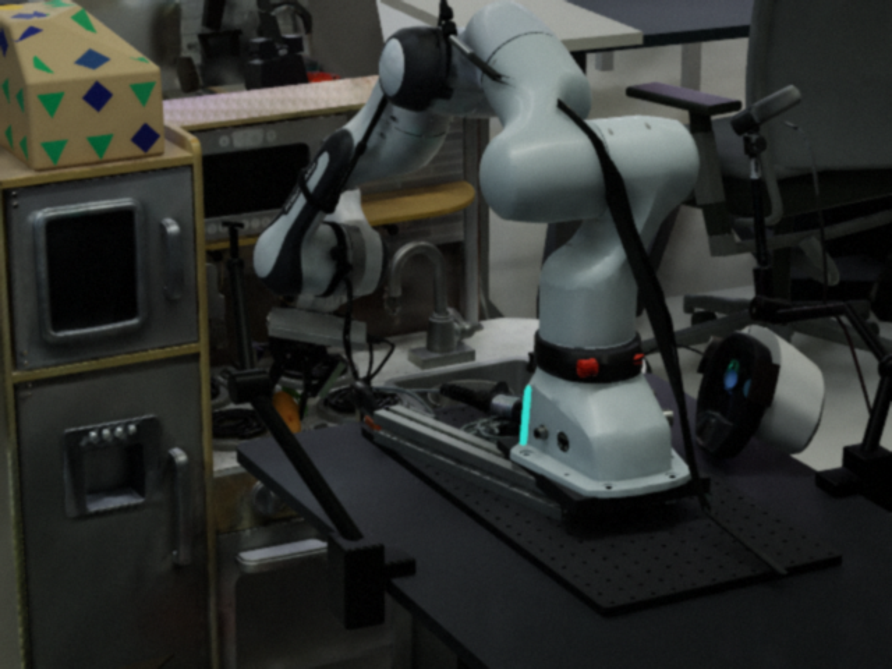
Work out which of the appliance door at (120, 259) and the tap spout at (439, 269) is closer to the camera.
The appliance door, I think.
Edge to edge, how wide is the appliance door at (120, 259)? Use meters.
Somewhere near 0.25 m.
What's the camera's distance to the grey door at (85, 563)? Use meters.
About 3.26 m from the camera.
